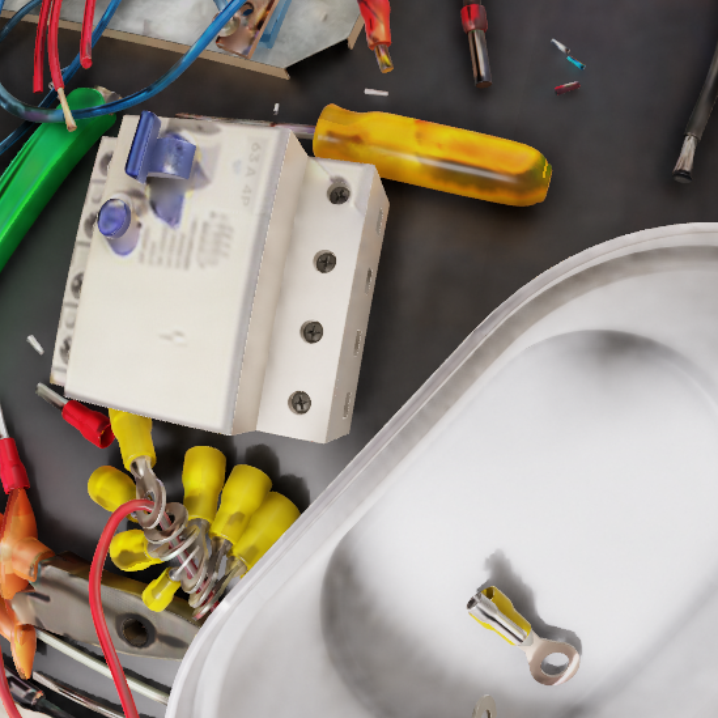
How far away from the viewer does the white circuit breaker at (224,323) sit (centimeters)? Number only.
15.5

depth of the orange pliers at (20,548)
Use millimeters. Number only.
216

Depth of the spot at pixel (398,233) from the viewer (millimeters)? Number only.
221

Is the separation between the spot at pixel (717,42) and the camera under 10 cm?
no

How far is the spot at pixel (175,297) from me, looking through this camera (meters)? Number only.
0.157

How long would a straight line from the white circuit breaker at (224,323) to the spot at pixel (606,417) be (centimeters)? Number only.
12.7

